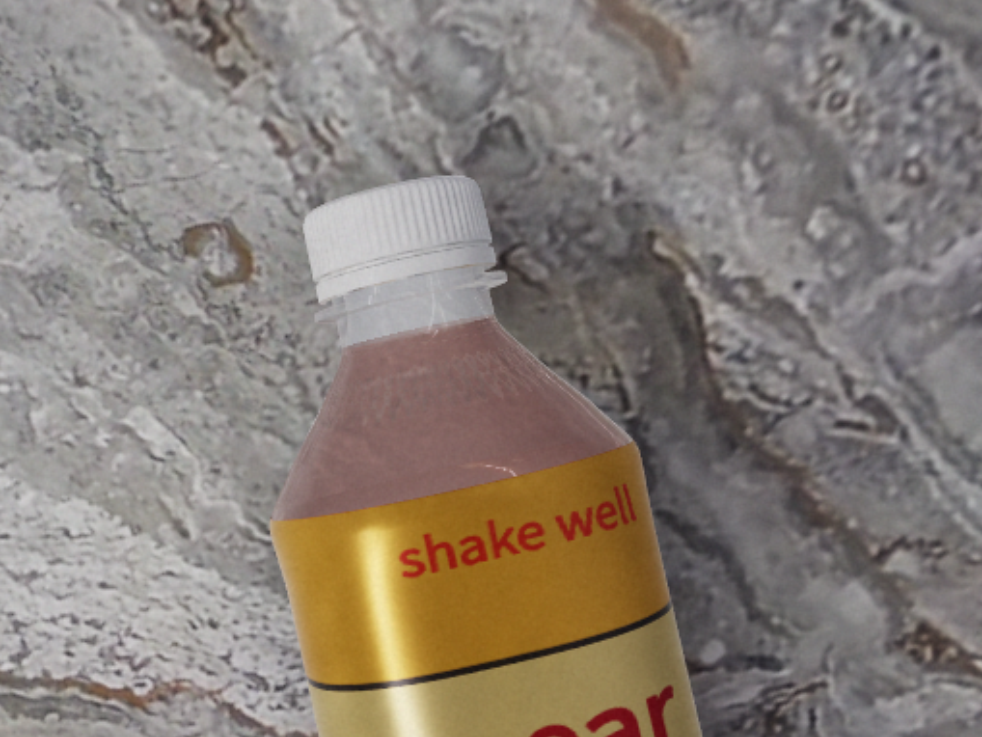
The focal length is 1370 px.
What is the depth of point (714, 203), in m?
0.266
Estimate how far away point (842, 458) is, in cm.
27.2
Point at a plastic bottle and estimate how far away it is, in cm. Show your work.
Location: (450, 581)
Edge pixels: (318, 733), (682, 652)
Span in the image = √((682 − 318)² + (733 − 652)²) = 373 px
Physical span ≈ 5.9 cm
Distance = focal length × physical span / span in the image = 1370 × 5.9 / 373 = 21.7 cm
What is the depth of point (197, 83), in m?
0.258
